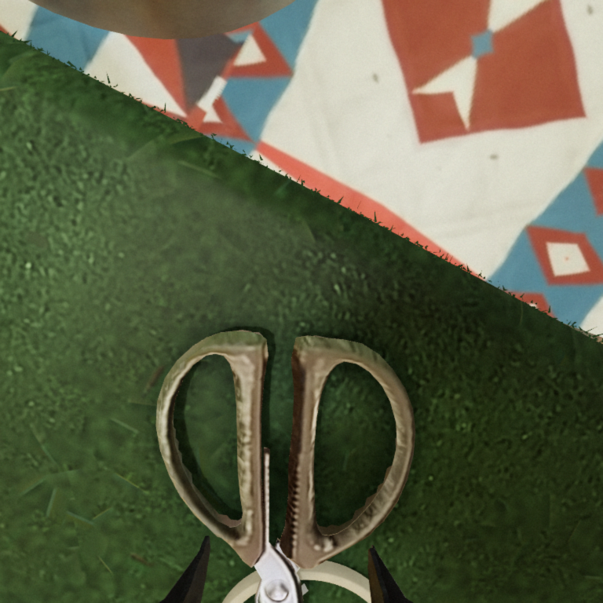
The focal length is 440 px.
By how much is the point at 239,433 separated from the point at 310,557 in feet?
0.202

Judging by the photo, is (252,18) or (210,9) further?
(252,18)

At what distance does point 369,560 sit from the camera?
13.9cm

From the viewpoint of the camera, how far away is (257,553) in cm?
18.5

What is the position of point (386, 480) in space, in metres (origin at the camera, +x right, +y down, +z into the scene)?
(0.036, 0.075, 0.183)

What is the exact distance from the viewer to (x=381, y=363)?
6.82 inches

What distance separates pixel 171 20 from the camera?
308mm

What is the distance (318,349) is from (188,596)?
8.8cm

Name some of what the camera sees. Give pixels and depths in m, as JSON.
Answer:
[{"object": "brown handled scissors", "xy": [310, 381], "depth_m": 0.173}]

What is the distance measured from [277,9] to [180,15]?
0.080 metres

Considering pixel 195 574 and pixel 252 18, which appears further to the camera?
pixel 252 18

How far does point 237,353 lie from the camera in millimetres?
171

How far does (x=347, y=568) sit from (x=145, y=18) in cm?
35.8

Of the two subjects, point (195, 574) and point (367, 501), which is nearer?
point (195, 574)

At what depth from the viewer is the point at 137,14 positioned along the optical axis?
11.70 inches

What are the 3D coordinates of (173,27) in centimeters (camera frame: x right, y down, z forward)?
(-9.3, -20.0, 32.1)

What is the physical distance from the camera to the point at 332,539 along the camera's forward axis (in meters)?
0.186

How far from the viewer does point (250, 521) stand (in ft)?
0.598
